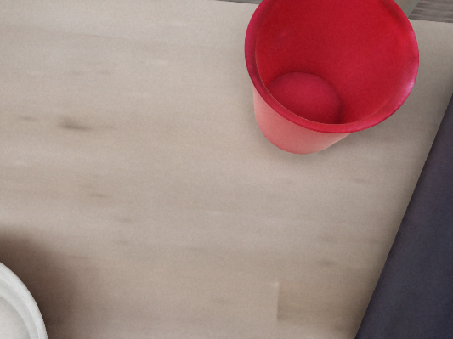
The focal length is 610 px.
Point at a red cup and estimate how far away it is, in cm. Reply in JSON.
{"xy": [334, 76], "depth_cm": 34.7}
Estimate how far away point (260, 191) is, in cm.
34.1
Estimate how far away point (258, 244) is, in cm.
33.3
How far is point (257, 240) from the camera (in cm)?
33.3
